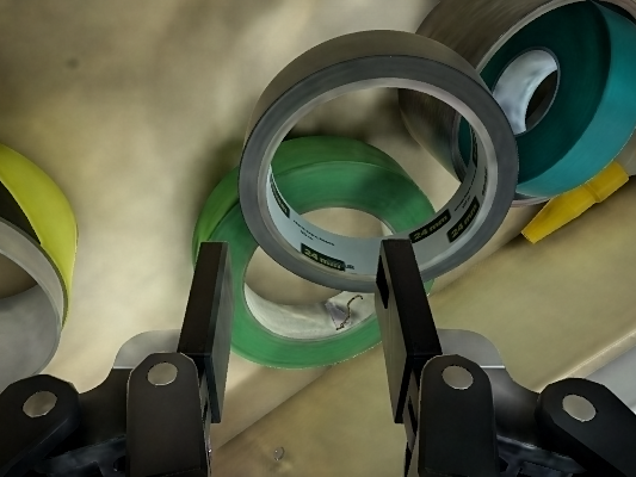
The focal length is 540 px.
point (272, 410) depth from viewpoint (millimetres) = 332
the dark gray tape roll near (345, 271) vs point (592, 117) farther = dark gray tape roll near (345, 271)
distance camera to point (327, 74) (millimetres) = 158
